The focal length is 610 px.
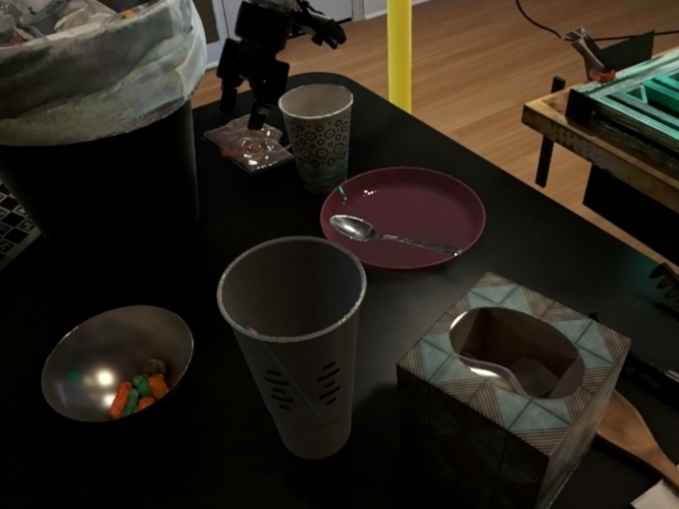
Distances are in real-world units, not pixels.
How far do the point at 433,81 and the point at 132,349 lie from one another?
2265mm

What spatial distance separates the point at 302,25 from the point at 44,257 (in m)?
0.48

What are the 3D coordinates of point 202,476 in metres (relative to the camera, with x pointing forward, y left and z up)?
(0.492, 0.110, -0.178)

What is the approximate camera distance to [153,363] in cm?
55.8

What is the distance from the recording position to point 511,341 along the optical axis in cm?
48.3

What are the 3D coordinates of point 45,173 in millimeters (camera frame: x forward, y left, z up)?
(568, 271, 75)

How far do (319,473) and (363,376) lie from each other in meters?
0.10

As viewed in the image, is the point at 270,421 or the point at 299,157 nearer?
the point at 270,421

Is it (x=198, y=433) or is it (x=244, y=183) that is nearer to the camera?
(x=198, y=433)

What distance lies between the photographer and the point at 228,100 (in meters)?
0.92

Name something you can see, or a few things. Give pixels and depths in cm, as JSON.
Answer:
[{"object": "clear plastic package", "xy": [241, 145], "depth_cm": 83.4}, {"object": "orange gummy sweet", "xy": [121, 402], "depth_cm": 54.1}, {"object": "white paper cup", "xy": [314, 135], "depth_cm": 70.6}, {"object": "tall plastic cup", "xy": [303, 361], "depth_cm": 38.6}, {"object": "tissue box", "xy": [445, 433], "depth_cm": 40.7}, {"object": "small metallic bowl", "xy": [94, 351], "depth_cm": 55.8}]

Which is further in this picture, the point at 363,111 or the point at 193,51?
the point at 363,111

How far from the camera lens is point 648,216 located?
726 millimetres

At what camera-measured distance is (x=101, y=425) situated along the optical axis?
1.540ft

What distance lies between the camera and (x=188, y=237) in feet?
2.36

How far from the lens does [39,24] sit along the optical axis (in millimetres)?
674

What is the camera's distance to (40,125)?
501mm

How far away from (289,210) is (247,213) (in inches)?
2.01
